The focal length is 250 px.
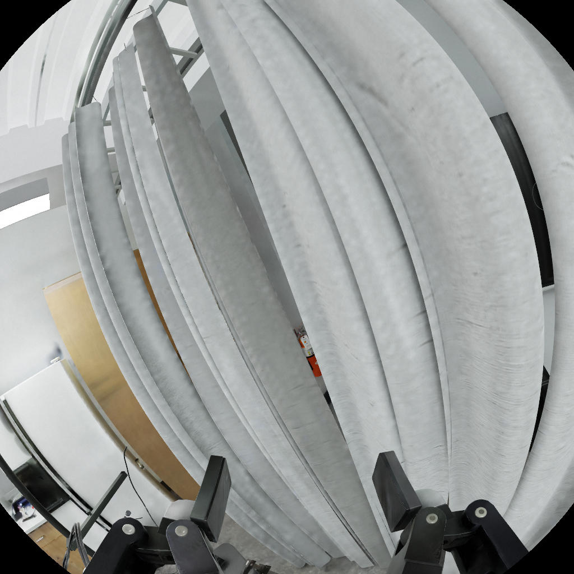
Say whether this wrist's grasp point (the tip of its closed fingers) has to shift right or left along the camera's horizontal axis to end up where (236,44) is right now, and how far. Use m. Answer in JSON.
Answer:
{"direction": "left", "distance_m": 0.080}

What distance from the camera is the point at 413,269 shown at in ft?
0.763

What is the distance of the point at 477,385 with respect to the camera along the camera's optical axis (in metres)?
0.206

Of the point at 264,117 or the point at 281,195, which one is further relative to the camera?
the point at 281,195

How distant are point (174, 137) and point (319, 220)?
328mm

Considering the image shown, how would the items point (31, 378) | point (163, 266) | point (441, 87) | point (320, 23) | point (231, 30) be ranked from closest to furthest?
point (441, 87)
point (320, 23)
point (231, 30)
point (163, 266)
point (31, 378)

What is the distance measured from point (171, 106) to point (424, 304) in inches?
20.97

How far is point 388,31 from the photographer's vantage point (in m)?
0.112

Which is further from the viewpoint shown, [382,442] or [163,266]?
[163,266]

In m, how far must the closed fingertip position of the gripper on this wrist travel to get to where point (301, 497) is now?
0.701

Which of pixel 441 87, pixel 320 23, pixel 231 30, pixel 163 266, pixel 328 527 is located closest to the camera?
pixel 441 87

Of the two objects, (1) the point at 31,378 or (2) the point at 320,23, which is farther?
(1) the point at 31,378

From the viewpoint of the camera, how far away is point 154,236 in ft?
1.513

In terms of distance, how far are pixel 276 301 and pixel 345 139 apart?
26.6 cm

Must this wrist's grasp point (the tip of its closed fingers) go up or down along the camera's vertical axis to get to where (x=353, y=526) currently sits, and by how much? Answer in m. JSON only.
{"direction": "down", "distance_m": 0.699}

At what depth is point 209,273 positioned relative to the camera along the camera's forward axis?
41.8cm

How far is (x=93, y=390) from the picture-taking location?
1.175 m

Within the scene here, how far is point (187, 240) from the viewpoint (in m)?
0.446

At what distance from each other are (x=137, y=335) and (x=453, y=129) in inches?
28.16

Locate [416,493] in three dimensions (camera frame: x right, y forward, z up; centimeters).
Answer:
(5.2, 6.5, -8.3)

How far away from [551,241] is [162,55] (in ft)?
2.368

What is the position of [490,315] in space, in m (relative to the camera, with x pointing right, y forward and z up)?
(0.178, 0.164, -0.025)

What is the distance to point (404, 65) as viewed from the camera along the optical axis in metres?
0.125

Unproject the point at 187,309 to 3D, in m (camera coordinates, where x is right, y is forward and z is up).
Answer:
(-0.206, 0.483, -0.047)

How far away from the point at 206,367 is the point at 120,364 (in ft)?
1.014

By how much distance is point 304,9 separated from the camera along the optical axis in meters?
0.170

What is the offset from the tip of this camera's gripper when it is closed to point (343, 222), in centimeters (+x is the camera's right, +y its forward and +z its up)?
(4.5, 12.0, 14.5)
